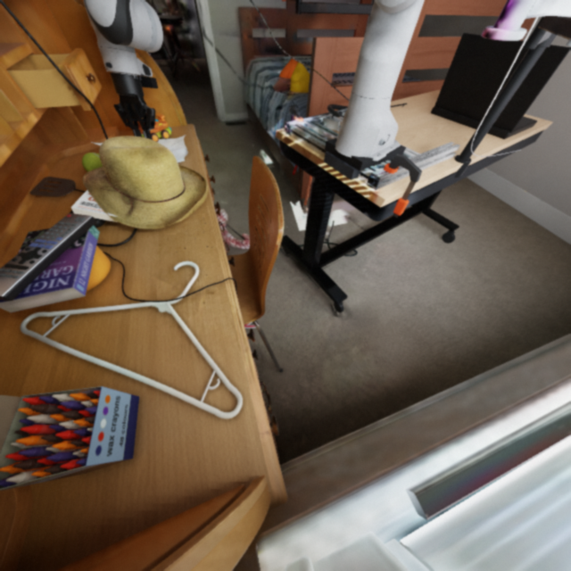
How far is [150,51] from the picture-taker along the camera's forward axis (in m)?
0.596

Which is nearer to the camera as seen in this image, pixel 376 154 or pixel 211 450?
pixel 211 450

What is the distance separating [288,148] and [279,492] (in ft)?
3.493

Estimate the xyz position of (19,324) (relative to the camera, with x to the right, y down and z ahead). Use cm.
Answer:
(-47.2, 6.9, 37.6)

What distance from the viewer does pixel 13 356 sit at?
13.55 inches

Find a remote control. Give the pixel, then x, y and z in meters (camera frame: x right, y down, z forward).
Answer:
[32,255], at (-0.411, -0.049, 0.345)

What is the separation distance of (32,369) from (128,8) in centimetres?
76.8

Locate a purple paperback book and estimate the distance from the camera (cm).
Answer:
[63, 273], 34.9 cm

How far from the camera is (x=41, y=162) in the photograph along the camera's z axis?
0.655 meters

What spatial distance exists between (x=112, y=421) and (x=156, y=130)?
94.5cm

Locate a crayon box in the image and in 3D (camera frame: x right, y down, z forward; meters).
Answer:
(107, 414), at (-0.207, 0.150, 0.247)

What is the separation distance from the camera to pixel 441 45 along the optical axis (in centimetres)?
131.5

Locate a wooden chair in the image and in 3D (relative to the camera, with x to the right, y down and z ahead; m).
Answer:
[251,272], at (-0.144, -0.054, 0.892)

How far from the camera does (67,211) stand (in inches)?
21.94

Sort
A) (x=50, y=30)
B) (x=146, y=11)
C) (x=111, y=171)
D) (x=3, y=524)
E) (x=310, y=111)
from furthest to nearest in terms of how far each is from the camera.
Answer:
(x=310, y=111) → (x=50, y=30) → (x=146, y=11) → (x=111, y=171) → (x=3, y=524)

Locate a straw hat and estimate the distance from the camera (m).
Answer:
[130, 190], 0.505 m

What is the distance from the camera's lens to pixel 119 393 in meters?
0.274

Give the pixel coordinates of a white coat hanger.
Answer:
(103, 363)

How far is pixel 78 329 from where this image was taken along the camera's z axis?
14.69 inches

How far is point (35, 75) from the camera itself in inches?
19.59

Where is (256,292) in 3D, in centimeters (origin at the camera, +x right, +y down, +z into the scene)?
(-11.2, 2.6, 81.9)

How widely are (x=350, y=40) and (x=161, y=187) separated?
1434 mm

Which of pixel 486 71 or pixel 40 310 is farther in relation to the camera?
pixel 486 71
